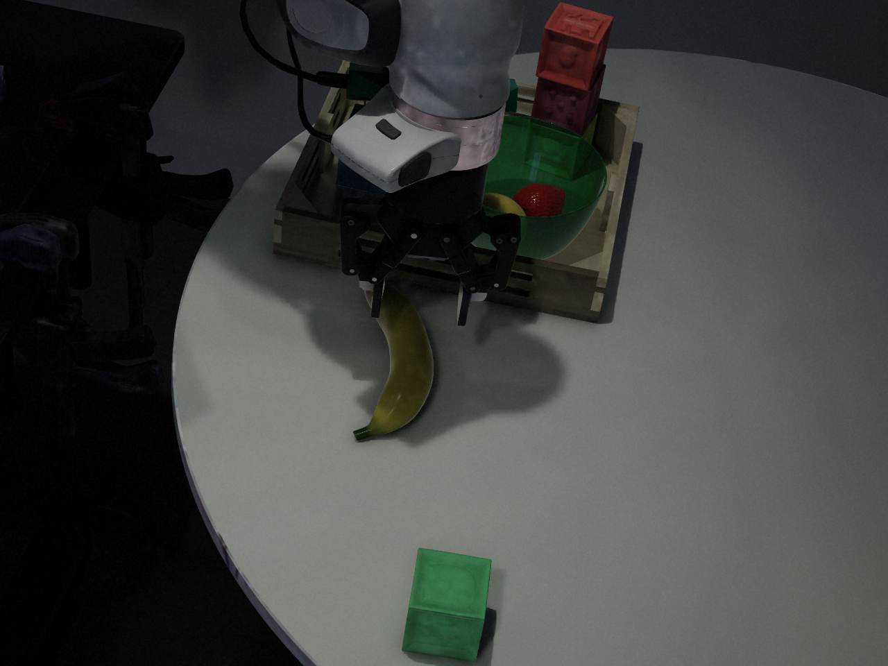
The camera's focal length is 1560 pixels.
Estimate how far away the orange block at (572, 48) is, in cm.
148.0
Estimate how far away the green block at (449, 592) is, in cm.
111.0
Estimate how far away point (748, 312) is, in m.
1.431
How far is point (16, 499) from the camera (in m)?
2.001
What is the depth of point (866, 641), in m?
1.168
